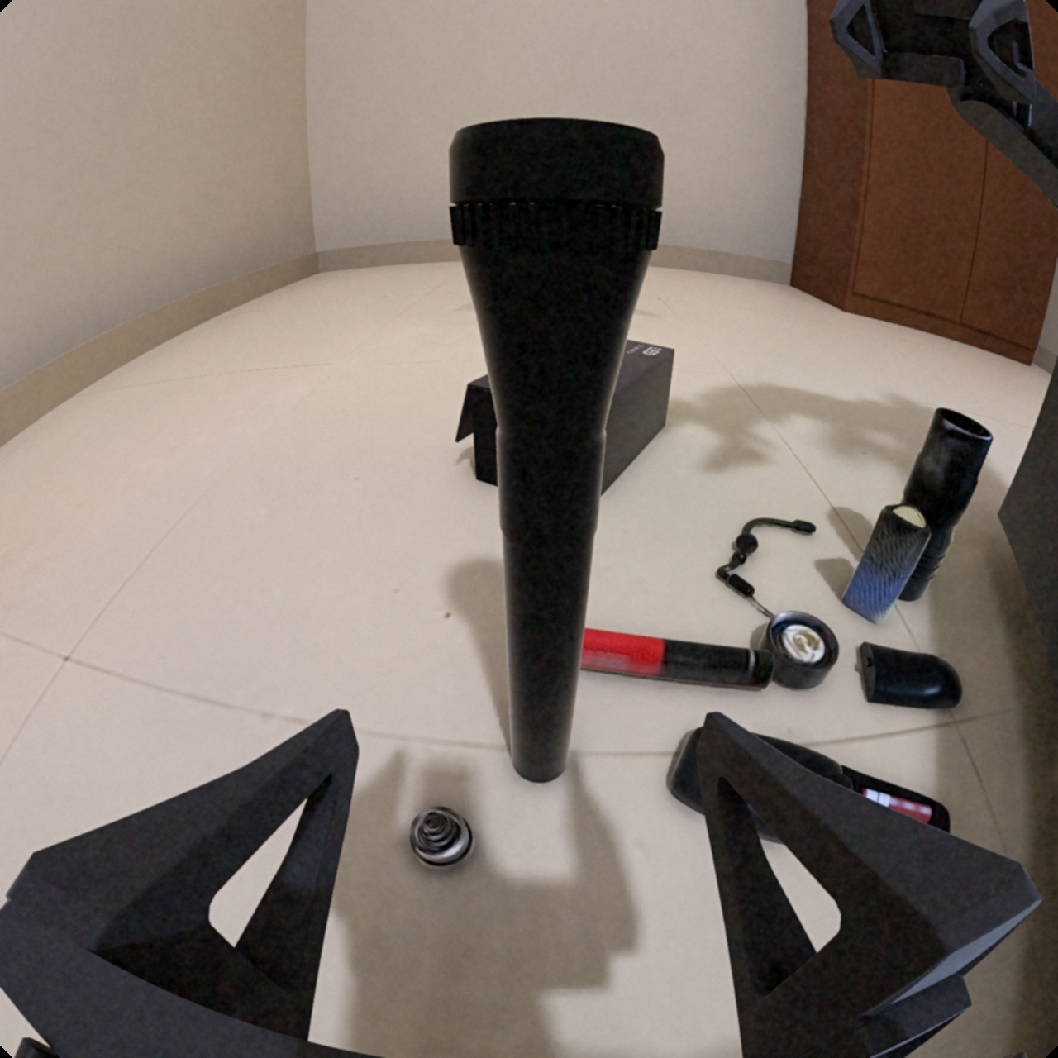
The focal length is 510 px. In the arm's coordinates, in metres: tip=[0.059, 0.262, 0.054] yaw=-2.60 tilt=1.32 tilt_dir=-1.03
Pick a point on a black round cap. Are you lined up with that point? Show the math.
Black round cap: pixel (791, 645)
Going straight down, the gripper lands at: (527, 882)
Gap right in the picture ≈ 0.153 m
Gap up in the picture ≈ 0.117 m
Picture right, in the arm's axes = (cos(yaw), sin(yaw)) = (cos(-2.60), sin(-2.60)) = (-0.857, -0.516)
Picture up, in the arm's axes = (-sin(yaw), cos(yaw)) = (0.516, -0.857)
Move = gap right · picture right + gap up · picture up = 0.153 · (-0.857, -0.516) + 0.117 · (0.516, -0.857) = (-0.071, -0.179) m
Goal = tip + move = (0.059, 0.262) + (-0.071, -0.179) = (-0.012, 0.083) m
Length of the move = √((-0.071)² + (-0.179)²) = 0.193 m
Lined up (within 0.02 m)? 0.193 ≥ 0.02, so no
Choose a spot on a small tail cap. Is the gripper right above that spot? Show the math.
Small tail cap: pixel (441, 836)
Going straight down, the gripper lands at: (527, 882)
Gap right in the picture ≈ -0.034 m
Gap up in the picture ≈ 0.013 m
Picture right, in the arm's axes = (cos(yaw), sin(yaw)) = (cos(-2.60), sin(-2.60)) = (-0.857, -0.516)
Picture up, in the arm's axes = (-sin(yaw), cos(yaw)) = (0.516, -0.857)
Move = gap right · picture right + gap up · picture up = -0.034 · (-0.857, -0.516) + 0.013 · (0.516, -0.857) = (0.036, 0.006) m
Goal = tip + move = (0.059, 0.262) + (0.036, 0.006) = (0.095, 0.268) m
Length of the move = √(0.036² + 0.006²) = 0.036 m
Lined up (within 0.02 m)? 0.036 ≥ 0.02, so no
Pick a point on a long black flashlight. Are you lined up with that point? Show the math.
Long black flashlight: pixel (577, 277)
Going straight down, the gripper lands at: (527, 882)
Gap right in the picture ≈ 0.010 m
Gap up in the picture ≈ 0.043 m
Picture right, in the arm's axes = (cos(yaw), sin(yaw)) = (cos(-2.60), sin(-2.60)) = (-0.857, -0.516)
Picture up, in the arm's axes = (-sin(yaw), cos(yaw)) = (0.516, -0.857)
Move = gap right · picture right + gap up · picture up = 0.010 · (-0.857, -0.516) + 0.043 · (0.516, -0.857) = (0.014, -0.042) m
Goal = tip + move = (0.059, 0.262) + (0.014, -0.042) = (0.073, 0.220) m
Length of the move = √(0.014² + (-0.042)²) = 0.044 m
Lined up (within 0.02 m)? 0.044 ≥ 0.02, so no
